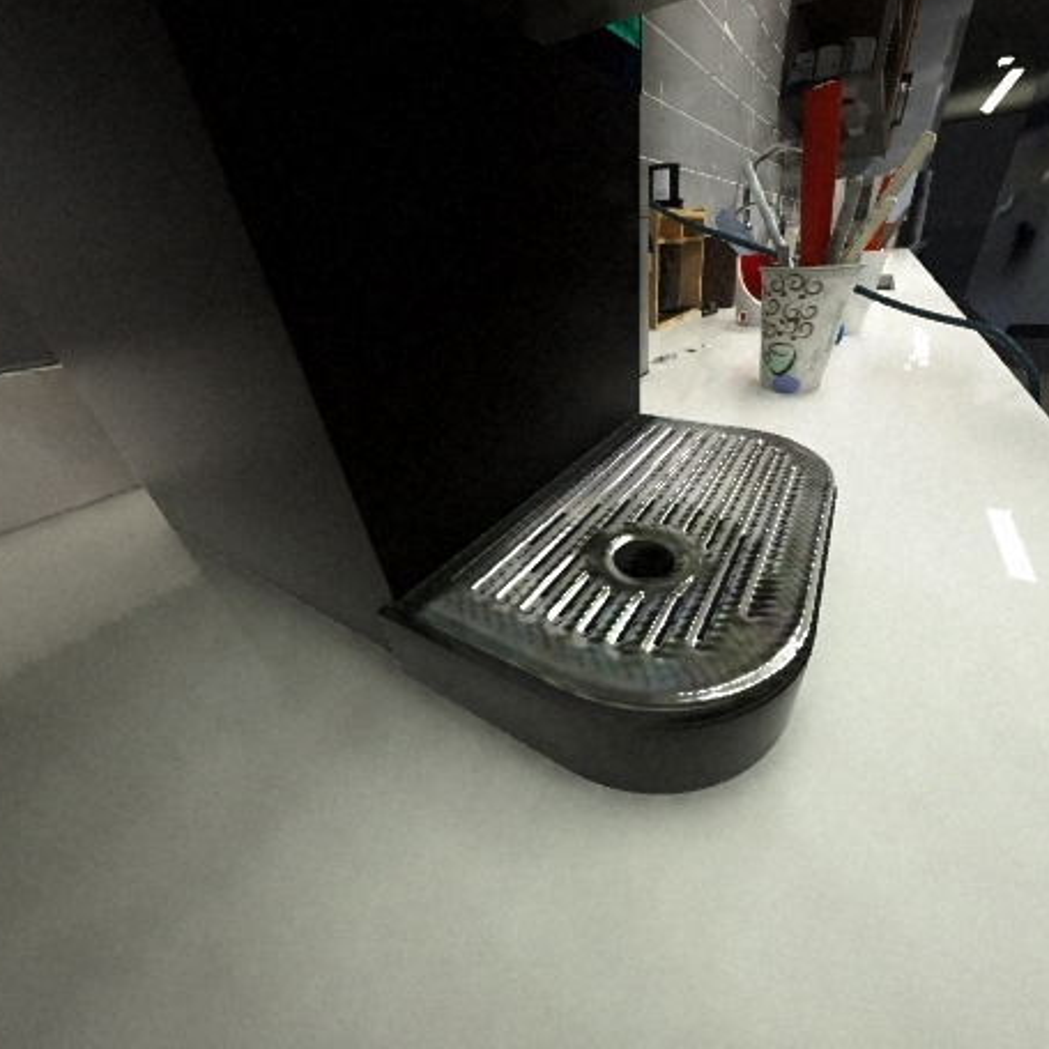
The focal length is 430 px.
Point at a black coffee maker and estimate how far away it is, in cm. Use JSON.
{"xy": [447, 192], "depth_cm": 13.0}
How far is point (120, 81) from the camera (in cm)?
9.1
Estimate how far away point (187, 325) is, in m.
0.128
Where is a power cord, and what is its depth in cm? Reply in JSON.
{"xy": [946, 320], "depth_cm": 45.4}
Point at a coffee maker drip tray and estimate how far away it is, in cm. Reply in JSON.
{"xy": [684, 613], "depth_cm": 13.4}
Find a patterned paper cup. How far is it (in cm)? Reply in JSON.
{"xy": [797, 300], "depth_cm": 38.3}
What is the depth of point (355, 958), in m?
0.101
